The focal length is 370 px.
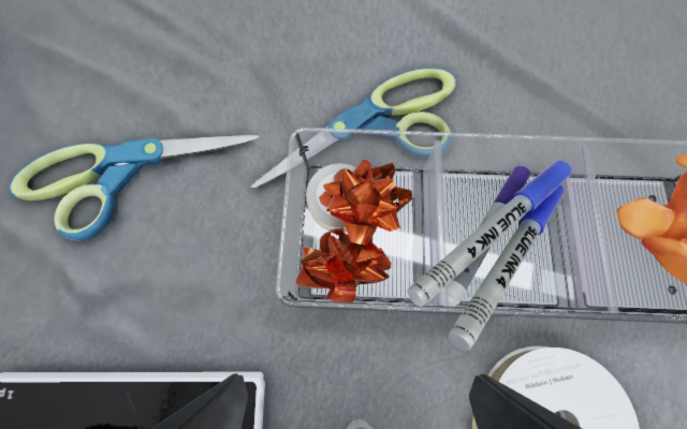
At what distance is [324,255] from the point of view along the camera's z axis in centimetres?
26.2

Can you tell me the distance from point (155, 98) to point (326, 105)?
0.529ft

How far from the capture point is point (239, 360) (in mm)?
277

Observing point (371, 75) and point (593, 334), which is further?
point (371, 75)

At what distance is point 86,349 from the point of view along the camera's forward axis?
0.916 feet

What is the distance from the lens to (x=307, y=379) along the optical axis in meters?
0.27

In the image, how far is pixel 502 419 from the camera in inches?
3.40

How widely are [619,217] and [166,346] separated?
361mm

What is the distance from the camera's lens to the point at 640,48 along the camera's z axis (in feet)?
1.18

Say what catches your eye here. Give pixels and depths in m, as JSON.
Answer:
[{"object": "marker", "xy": [478, 240], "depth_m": 0.247}, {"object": "red bow decoration", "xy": [327, 267], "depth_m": 0.250}, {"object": "blue green scissors", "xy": [136, 154], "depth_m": 0.315}]

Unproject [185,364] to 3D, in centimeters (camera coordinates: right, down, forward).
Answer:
(-11.9, 11.3, 27.6)

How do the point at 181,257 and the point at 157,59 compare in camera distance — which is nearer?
the point at 181,257

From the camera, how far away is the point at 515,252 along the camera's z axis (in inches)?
9.78

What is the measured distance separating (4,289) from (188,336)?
0.511 ft

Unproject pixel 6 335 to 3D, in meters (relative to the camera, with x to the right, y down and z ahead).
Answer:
(-0.258, 0.093, 0.282)

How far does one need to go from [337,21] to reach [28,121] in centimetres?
30.4

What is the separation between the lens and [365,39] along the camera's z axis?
362 mm

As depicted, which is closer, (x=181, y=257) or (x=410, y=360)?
(x=410, y=360)
